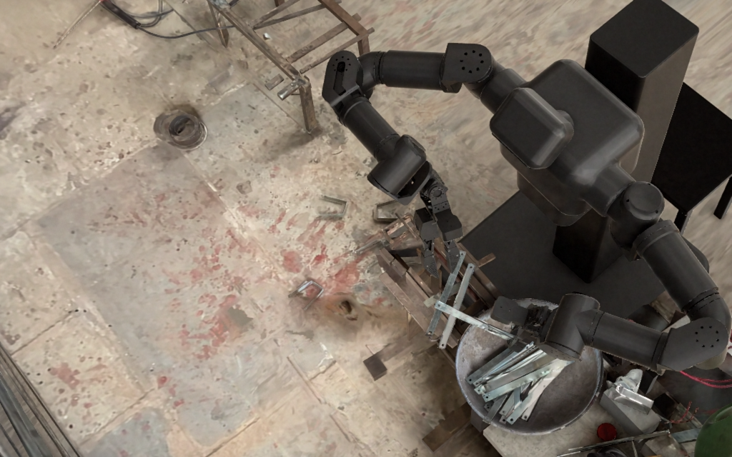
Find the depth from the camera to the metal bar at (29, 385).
~3.29 metres
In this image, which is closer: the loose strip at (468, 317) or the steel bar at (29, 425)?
The loose strip
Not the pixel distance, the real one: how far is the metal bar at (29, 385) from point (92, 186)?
~0.75 metres
